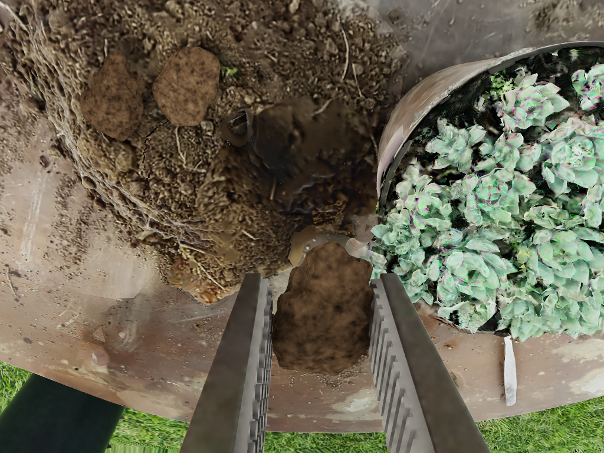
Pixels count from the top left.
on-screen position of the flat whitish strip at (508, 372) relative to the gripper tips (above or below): below
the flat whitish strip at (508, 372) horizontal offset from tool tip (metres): right 0.206
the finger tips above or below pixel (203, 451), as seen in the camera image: above
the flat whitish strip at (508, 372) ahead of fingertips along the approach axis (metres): 0.171
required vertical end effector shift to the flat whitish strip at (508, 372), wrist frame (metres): down 0.238
